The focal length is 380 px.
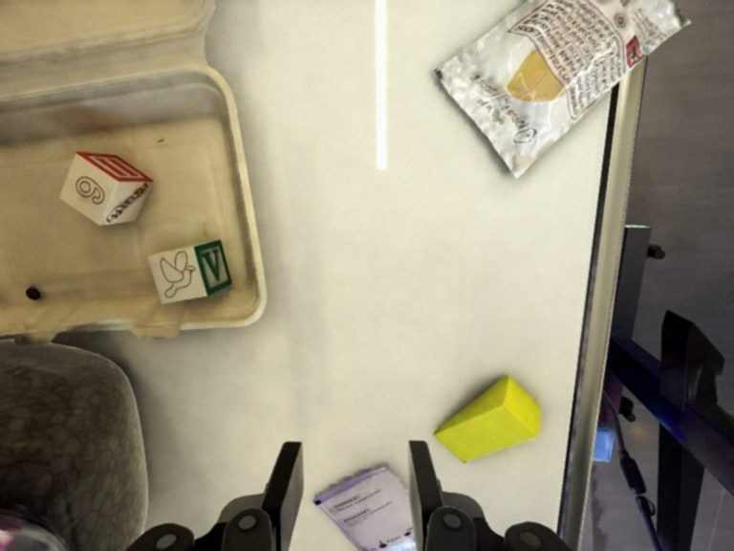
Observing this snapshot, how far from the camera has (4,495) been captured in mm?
179

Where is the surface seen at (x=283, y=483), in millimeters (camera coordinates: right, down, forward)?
(-27, 67, 121)

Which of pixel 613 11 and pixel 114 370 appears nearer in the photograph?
pixel 613 11

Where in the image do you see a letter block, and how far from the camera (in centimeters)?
(183, 267), 21.7 centimeters

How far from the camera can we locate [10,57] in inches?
7.98

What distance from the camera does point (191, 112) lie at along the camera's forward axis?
0.729 ft

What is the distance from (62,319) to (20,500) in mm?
113

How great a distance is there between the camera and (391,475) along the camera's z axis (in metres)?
0.264

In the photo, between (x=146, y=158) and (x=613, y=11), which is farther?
(x=146, y=158)

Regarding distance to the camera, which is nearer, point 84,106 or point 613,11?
point 613,11

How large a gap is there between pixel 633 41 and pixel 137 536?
419 millimetres

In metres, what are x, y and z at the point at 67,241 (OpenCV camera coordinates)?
(-0.205, -0.023, 0.257)

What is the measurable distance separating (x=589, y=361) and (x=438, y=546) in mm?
242

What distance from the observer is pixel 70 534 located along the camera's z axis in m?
0.204

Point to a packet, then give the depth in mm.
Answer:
(549,68), 188 mm

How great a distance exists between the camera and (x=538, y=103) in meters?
0.192

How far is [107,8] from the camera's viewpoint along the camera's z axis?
19.7 centimetres

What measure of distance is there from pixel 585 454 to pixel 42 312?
0.422m

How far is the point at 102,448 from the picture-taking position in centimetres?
22.3
